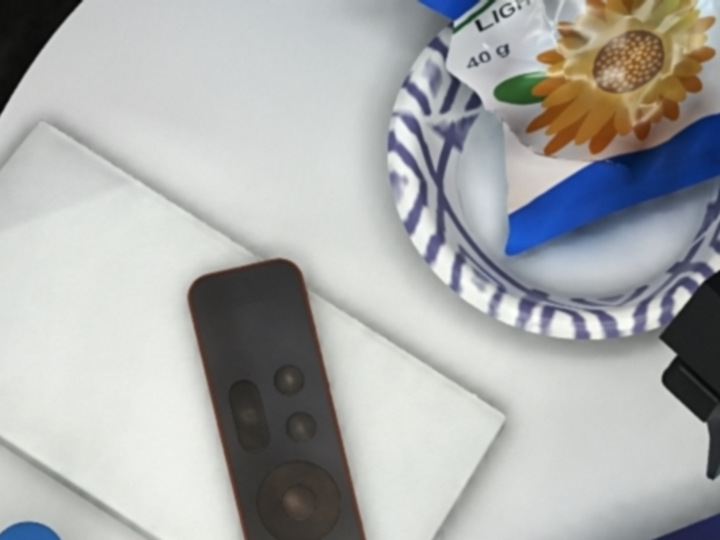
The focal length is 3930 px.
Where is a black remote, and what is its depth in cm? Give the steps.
Pixel: (281, 384)
Endpoints: (223, 449), (337, 422)
Apparent span = √((337 − 223)² + (449 − 422)²) = 117 px
Real span ≈ 4.5 cm
Distance = focal length × real span ÷ apparent span = 3930 × 4.5 ÷ 117 = 151.2 cm
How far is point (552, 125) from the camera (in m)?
1.517
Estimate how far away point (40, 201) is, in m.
1.547
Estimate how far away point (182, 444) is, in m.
1.524
